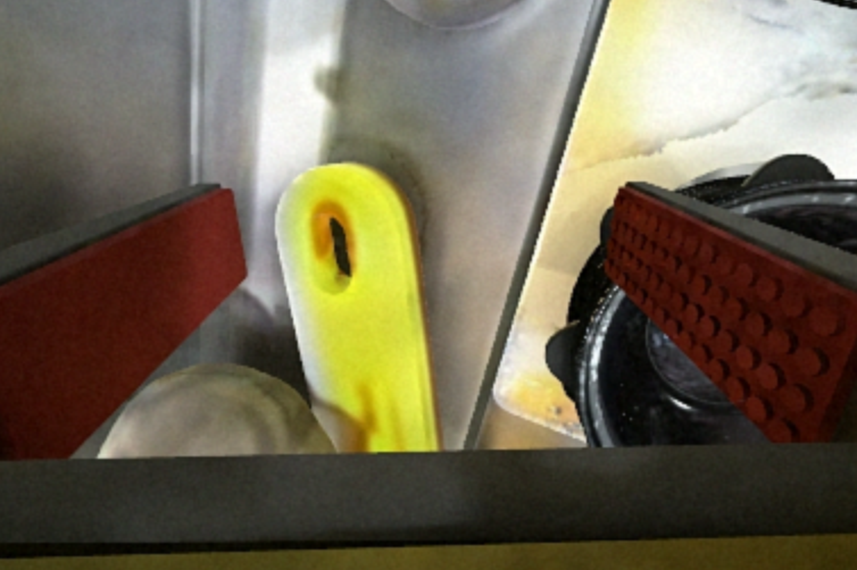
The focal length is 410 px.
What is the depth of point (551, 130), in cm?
8.3
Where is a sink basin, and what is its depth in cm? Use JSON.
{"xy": [505, 428], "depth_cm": 29.6}
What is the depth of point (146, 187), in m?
0.09
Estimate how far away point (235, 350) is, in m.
0.11
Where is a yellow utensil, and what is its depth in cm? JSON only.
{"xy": [351, 346], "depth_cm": 9.5}
